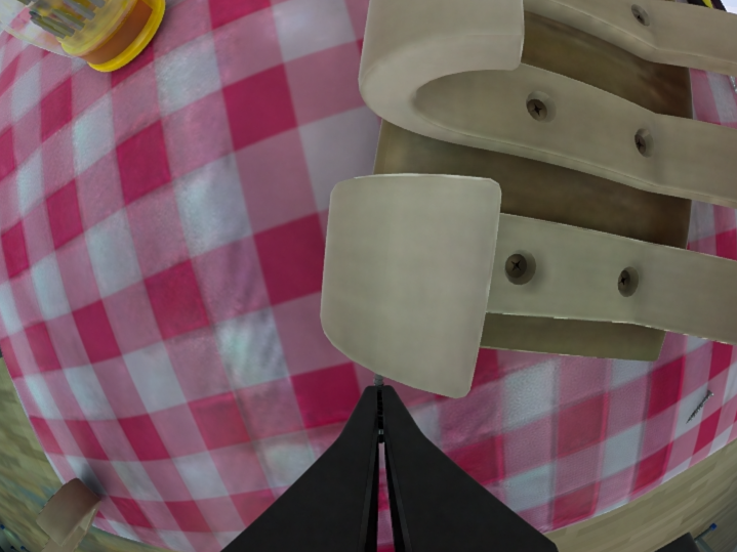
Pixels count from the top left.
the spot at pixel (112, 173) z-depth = 12 cm.
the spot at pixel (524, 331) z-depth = 9 cm.
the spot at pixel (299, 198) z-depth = 13 cm.
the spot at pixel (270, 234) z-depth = 13 cm.
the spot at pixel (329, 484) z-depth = 5 cm.
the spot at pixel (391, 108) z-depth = 6 cm.
